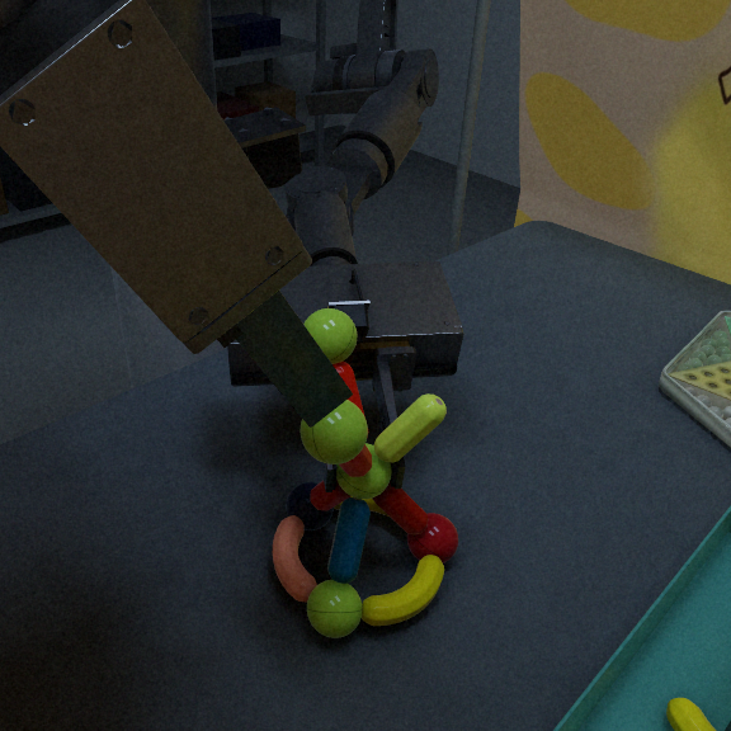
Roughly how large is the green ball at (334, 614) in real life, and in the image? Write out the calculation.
Physical span ≈ 3.3 cm
Edge pixels: (334, 581), (334, 638)
Apparent span = 638 − 581 = 57 px
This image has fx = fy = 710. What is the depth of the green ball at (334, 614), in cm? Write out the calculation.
Distance from the camera = focal length × physical span ÷ apparent span = 710 × 3.3 ÷ 57 = 41.1 cm
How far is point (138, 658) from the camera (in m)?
0.436
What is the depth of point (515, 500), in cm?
53.8
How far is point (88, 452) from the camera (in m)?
0.593
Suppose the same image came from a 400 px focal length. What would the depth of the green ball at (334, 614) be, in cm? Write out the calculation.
Distance from the camera = focal length × physical span ÷ apparent span = 400 × 3.3 ÷ 57 = 23.2 cm
